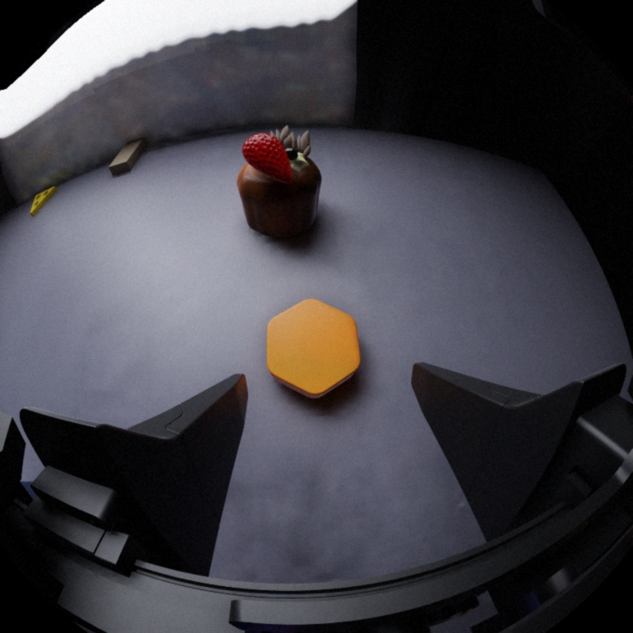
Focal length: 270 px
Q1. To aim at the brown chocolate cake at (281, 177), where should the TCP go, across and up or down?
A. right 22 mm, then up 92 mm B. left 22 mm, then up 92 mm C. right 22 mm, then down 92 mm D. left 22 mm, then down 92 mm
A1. B

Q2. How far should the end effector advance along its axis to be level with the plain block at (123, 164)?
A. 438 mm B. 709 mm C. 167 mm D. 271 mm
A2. C

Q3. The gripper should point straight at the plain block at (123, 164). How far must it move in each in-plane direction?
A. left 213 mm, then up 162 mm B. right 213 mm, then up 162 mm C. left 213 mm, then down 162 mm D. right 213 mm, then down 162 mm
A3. A

